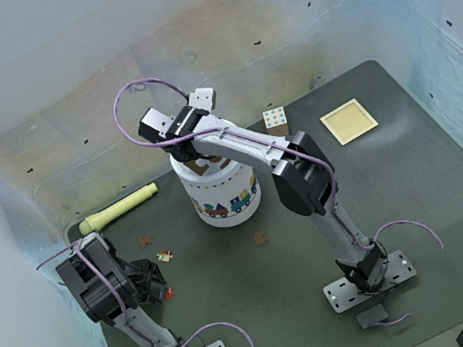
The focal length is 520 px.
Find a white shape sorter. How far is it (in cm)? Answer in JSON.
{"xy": [214, 173], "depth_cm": 118.5}
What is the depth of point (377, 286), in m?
1.126
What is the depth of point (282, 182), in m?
0.862
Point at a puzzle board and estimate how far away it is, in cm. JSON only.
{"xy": [354, 126], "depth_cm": 139.5}
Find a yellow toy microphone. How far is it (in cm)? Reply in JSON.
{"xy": [140, 194], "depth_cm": 145.8}
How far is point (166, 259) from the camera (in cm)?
137.8
